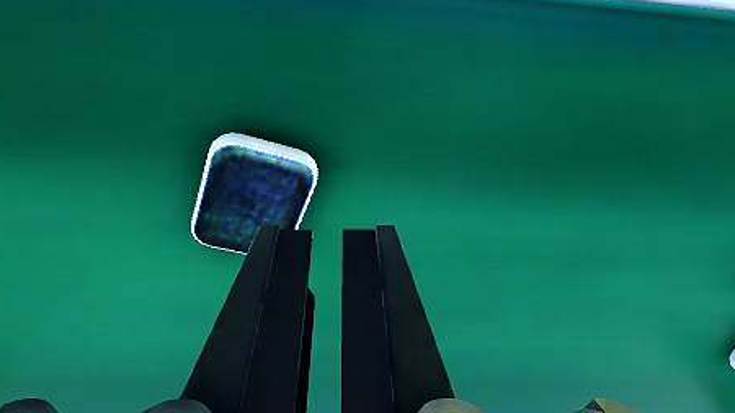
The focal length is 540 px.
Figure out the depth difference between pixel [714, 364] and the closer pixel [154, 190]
0.109 m
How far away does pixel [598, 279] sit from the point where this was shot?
0.247 m
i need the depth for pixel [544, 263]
0.236 m
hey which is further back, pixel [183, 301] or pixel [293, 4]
pixel [183, 301]
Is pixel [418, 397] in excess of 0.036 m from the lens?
yes
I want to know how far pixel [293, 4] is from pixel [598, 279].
0.180 m
